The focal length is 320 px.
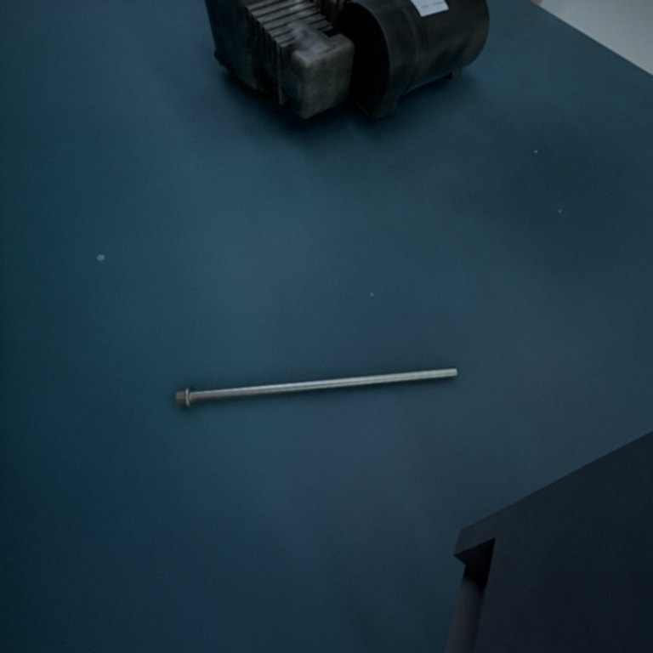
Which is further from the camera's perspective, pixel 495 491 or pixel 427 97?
pixel 427 97

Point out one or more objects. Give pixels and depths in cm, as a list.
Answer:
- thin metal rod [323, 383]: 17.2 cm

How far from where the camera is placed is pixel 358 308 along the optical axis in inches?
7.83

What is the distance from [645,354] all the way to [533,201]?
0.129 metres

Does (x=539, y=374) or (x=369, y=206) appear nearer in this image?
(x=539, y=374)

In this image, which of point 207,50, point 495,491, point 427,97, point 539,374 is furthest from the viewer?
point 207,50

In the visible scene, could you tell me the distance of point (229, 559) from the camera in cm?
14.3

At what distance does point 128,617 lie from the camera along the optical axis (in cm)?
13.4

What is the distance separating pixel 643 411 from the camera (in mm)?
178

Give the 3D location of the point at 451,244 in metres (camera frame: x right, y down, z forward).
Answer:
(0.088, -0.058, 0.223)

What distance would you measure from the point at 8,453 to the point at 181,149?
231 mm

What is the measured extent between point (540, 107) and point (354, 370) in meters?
0.313

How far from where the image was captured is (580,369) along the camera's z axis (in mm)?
187

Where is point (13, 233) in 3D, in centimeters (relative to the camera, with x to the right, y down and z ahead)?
(-21.2, -6.3, 21.4)

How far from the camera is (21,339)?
183 millimetres

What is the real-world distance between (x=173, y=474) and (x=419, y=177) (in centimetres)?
26.0

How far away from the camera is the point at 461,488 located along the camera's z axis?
15.8cm

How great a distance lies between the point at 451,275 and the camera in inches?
8.33
